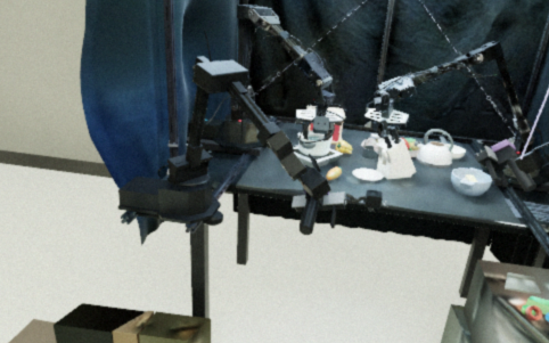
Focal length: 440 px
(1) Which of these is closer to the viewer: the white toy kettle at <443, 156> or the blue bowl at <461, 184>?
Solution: The blue bowl.
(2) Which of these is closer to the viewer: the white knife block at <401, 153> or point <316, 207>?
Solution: Point <316, 207>.
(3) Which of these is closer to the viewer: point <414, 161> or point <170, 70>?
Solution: Point <170, 70>.
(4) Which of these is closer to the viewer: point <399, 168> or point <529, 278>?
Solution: Point <529, 278>.
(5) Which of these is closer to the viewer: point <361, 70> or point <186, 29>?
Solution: Point <186, 29>.
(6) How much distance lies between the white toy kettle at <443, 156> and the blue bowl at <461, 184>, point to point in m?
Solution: 0.24 m.
